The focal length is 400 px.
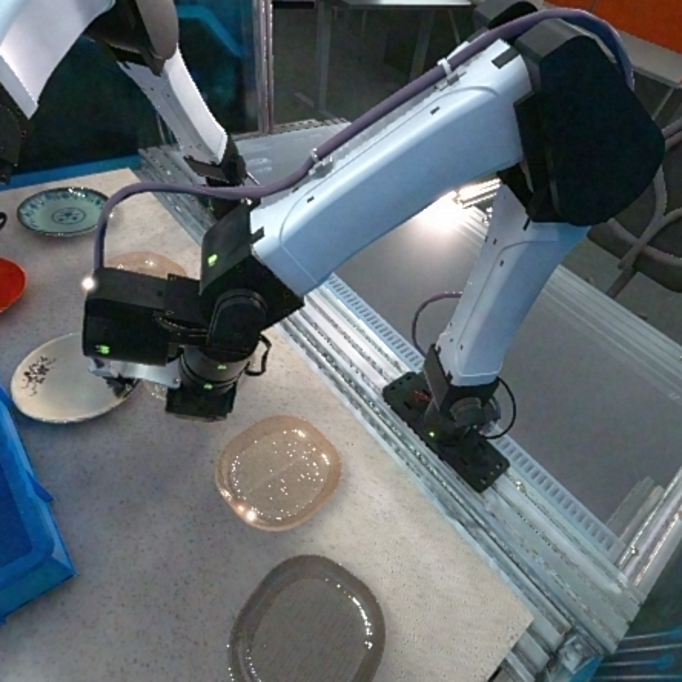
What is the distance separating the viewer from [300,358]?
626mm

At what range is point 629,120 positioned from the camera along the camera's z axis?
0.227 meters

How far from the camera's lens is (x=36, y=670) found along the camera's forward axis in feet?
1.123

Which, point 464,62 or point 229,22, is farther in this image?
point 229,22

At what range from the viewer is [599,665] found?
385 millimetres

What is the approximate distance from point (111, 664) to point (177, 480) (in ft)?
0.602

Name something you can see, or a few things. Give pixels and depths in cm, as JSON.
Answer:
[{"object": "clear pinkish plate", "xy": [257, 481], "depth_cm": 48.0}, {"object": "teal patterned plate", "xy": [79, 201], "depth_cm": 82.4}]

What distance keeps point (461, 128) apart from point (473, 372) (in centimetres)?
24.2

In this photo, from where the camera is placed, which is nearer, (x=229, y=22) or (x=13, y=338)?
(x=13, y=338)

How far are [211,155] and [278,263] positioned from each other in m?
0.516

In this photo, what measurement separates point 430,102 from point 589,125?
0.087 meters

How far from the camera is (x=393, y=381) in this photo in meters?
0.595

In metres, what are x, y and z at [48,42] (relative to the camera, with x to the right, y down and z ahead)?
(-0.250, -0.252, 0.392)

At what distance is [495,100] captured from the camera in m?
0.224

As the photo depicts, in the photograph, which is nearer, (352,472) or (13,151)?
(13,151)

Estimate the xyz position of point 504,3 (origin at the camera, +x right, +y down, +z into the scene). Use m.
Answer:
(0.092, -0.184, 0.242)

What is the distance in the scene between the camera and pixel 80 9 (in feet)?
1.371

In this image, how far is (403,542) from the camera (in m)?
0.448
